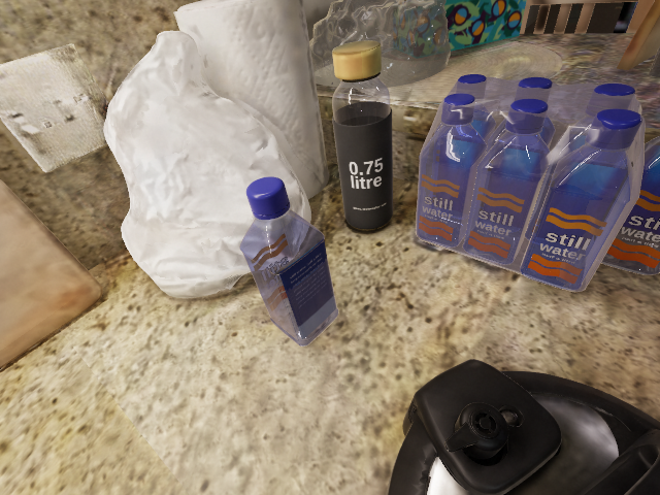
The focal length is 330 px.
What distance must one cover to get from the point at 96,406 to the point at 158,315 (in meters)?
0.113

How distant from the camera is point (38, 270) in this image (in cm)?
38.5

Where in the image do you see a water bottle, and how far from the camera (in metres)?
[292,262], 0.273 metres

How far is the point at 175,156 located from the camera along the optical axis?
0.382 meters

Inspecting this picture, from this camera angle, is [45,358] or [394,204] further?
[394,204]

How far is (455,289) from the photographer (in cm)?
38.3

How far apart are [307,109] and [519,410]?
0.440 metres

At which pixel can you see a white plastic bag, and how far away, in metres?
[185, 195], 0.371 metres

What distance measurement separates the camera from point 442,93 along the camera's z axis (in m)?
0.495

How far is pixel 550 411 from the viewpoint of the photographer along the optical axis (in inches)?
9.23

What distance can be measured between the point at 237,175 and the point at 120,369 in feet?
0.824

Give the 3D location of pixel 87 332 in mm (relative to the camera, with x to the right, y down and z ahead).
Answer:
(-301, 106, 410)

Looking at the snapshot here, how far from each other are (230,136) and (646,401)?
1.561 feet

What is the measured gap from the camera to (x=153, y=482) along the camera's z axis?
0.278 meters

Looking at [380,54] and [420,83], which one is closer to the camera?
[380,54]

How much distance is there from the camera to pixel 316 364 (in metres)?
0.337

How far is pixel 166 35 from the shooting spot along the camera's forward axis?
0.372 metres

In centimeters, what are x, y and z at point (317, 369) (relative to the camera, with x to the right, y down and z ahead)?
(-1.3, 12.3, 33.3)

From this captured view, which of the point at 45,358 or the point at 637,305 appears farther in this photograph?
the point at 45,358

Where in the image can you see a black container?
(359, 134)
